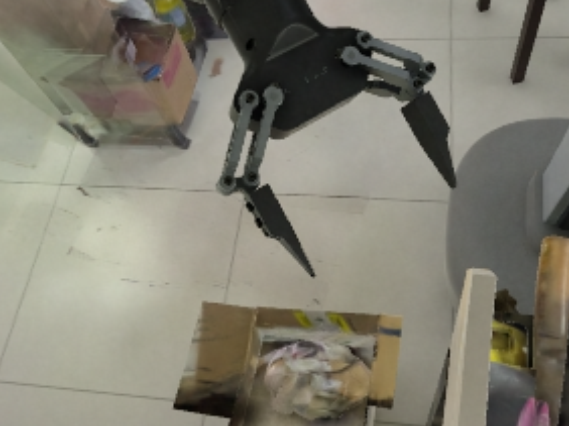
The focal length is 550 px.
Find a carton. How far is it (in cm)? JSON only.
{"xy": [311, 420], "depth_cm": 115.4}
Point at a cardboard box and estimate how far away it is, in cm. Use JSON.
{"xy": [150, 43], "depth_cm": 156.9}
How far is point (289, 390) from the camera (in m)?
1.14
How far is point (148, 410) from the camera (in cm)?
136.5
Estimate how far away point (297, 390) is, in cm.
113.9
